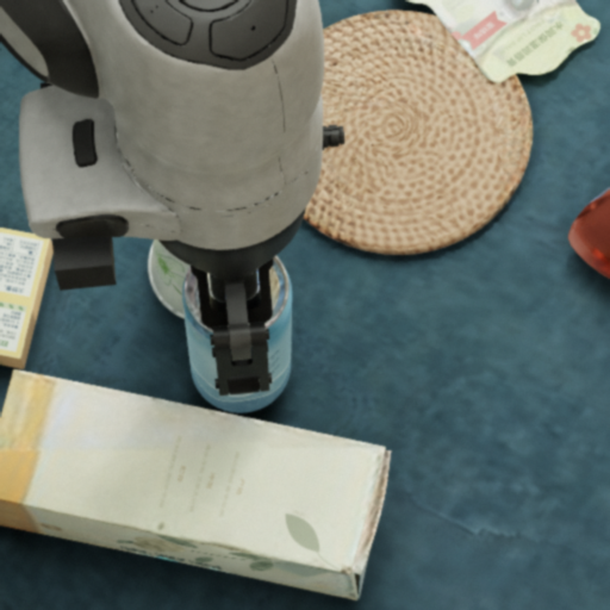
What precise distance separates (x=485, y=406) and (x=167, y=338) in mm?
186

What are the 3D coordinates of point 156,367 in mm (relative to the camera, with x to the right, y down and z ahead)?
(-85, 36, 1317)

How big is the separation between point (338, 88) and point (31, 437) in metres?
0.29

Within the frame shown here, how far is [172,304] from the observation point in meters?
1.32

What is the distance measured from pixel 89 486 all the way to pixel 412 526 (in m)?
0.19

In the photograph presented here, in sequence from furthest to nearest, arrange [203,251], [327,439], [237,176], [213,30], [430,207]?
[430,207] → [327,439] → [203,251] → [237,176] → [213,30]

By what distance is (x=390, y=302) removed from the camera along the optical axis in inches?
52.37

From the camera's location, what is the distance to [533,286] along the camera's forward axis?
4.375ft

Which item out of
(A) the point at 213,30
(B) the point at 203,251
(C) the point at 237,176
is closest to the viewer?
(A) the point at 213,30

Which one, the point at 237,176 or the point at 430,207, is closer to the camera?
the point at 237,176

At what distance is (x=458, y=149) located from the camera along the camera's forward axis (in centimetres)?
135.3

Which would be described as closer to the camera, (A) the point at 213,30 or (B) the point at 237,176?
(A) the point at 213,30

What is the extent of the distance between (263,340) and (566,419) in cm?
30.7

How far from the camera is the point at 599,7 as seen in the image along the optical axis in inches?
54.87

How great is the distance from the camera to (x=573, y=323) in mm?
1326

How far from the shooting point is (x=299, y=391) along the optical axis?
1.31 meters

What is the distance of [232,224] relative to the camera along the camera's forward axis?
97.6cm

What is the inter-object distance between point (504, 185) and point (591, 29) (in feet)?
0.39

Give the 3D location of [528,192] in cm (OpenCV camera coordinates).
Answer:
(13.1, -6.6, 135.3)

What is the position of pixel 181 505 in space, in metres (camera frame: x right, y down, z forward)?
(-0.065, 0.106, 1.216)

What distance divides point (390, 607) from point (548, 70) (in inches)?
13.21

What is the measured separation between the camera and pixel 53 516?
122.8 cm

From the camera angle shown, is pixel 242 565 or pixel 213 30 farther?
pixel 242 565
